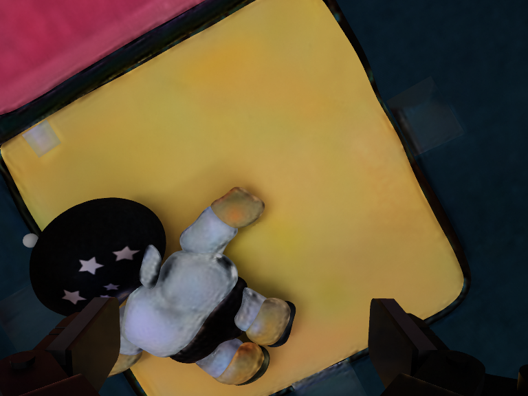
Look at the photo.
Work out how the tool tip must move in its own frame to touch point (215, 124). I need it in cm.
left: 2.5cm, then up: 7.1cm, then forward: 19.1cm

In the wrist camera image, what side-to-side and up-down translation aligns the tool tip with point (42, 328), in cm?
left: 17.3cm, then down: 9.7cm

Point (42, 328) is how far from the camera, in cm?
approximately 35.1cm

